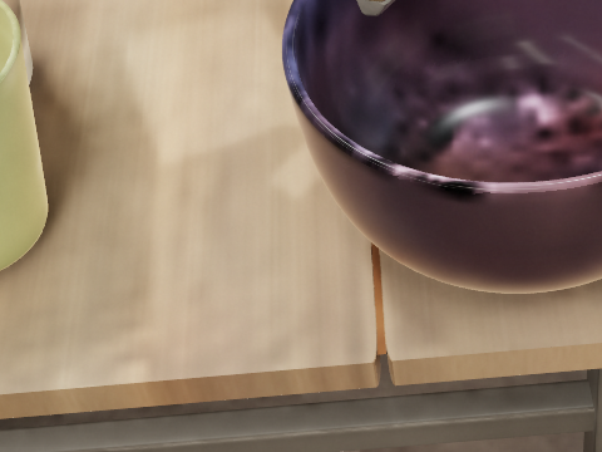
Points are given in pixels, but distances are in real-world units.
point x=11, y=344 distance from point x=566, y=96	20.9 centimeters.
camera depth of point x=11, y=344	43.7 centimeters.
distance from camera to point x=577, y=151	45.4 centimeters.
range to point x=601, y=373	50.2 centimeters.
